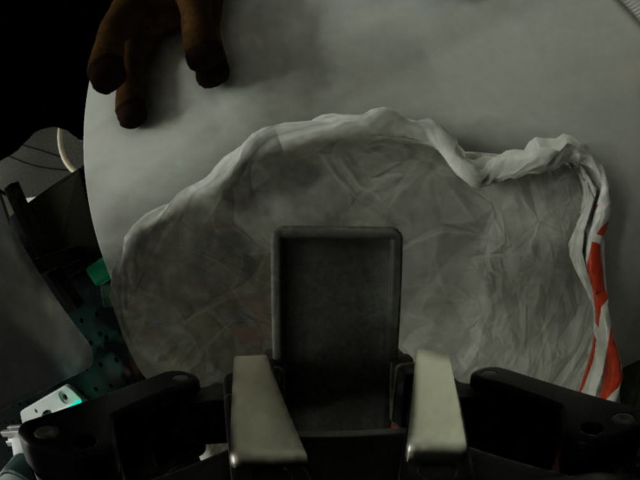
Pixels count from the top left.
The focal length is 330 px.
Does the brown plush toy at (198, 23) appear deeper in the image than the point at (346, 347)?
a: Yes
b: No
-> a
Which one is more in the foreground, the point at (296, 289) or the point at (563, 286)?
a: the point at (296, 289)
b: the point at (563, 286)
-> a
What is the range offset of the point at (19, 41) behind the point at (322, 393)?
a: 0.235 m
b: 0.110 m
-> a
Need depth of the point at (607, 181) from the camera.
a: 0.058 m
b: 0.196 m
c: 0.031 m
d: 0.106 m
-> b
